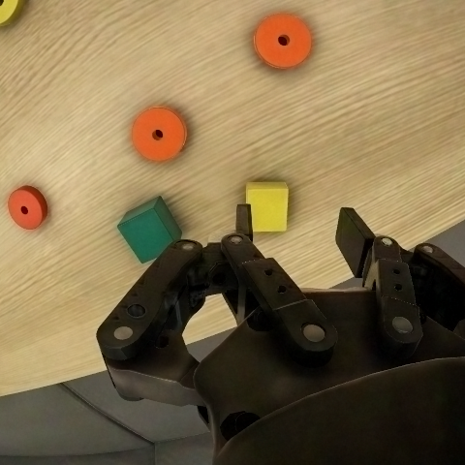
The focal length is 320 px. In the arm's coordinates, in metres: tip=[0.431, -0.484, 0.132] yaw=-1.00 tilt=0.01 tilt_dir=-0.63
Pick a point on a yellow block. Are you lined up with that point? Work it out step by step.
Yellow block: at (258, 194)
Going straight down, the gripper lands at: (281, 192)
Offset right in the image: about -0.016 m
Offset up in the image: about -0.002 m
Image right, in the arm's axes = (cos(yaw), sin(yaw)) = (cos(-1.00), sin(-1.00)) = (0.540, -0.841)
Image up, in the arm's axes = (-sin(yaw), cos(yaw)) = (0.841, 0.540)
Move = offset right * image right + offset up * image up = -0.016 * (0.540, -0.841) + (-0.002) * (0.841, 0.540) = (-0.010, 0.012) m
New position = tip + move = (0.431, -0.484) + (-0.010, 0.012) = (0.421, -0.472) m
Distance to move = sqrt((-0.010)^2 + 0.012^2) = 0.016 m
Lined up (within 0.02 m)? 0.016 < 0.02, so yes
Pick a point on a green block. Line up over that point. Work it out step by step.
Green block: at (147, 240)
Going straight down, the gripper lands at: (281, 192)
Offset right in the image: about -0.092 m
Offset up in the image: about -0.034 m
Image right, in the arm's axes = (cos(yaw), sin(yaw)) = (cos(-1.00), sin(-1.00)) = (0.540, -0.841)
Image up, in the arm's axes = (-sin(yaw), cos(yaw)) = (0.841, 0.540)
Move = offset right * image right + offset up * image up = -0.092 * (0.540, -0.841) + (-0.034) * (0.841, 0.540) = (-0.078, 0.059) m
New position = tip + move = (0.431, -0.484) + (-0.078, 0.059) = (0.353, -0.425) m
Distance to move = sqrt((-0.078)^2 + 0.059^2) = 0.098 m
Lined up before moving (within 0.02 m)? 0.098 >= 0.02, so no
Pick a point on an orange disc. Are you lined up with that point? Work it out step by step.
Orange disc: at (141, 137)
Going straight down, the gripper lands at: (281, 192)
Offset right in the image: about -0.092 m
Offset up in the image: about 0.036 m
Image right, in the arm's axes = (cos(yaw), sin(yaw)) = (cos(-1.00), sin(-1.00)) = (0.540, -0.841)
Image up, in the arm's axes = (-sin(yaw), cos(yaw)) = (0.841, 0.540)
Move = offset right * image right + offset up * image up = -0.092 * (0.540, -0.841) + 0.036 * (0.841, 0.540) = (-0.019, 0.097) m
New position = tip + move = (0.431, -0.484) + (-0.019, 0.097) = (0.412, -0.387) m
Distance to move = sqrt((-0.019)^2 + 0.097^2) = 0.099 m
Lined up (within 0.02 m)? 0.099 >= 0.02, so no
